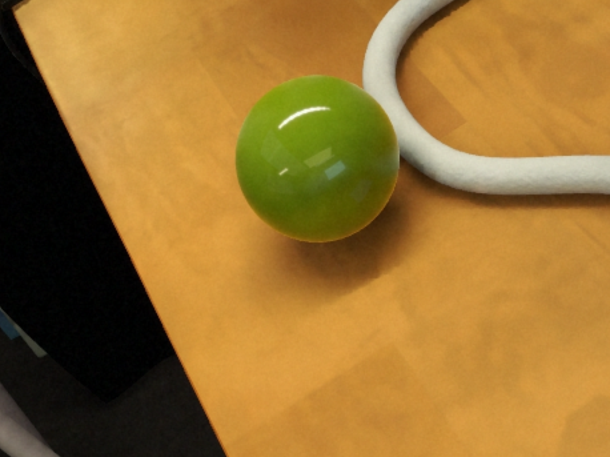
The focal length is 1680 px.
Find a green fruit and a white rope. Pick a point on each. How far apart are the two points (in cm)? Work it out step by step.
Green fruit: at (296, 148), depth ≈ 62.3 cm
White rope: at (390, 37), depth ≈ 73.0 cm
Gap in the image plane ≈ 6.9 cm
Depth gap = 73.0 - 62.3 = 10.7 cm
Straight-line distance = √(gap in the image plane² + depth gap²) = √(6.9² + 10.7²) = 12.7 cm
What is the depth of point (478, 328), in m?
0.598
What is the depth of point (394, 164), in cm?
64.2
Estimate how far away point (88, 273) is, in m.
1.990
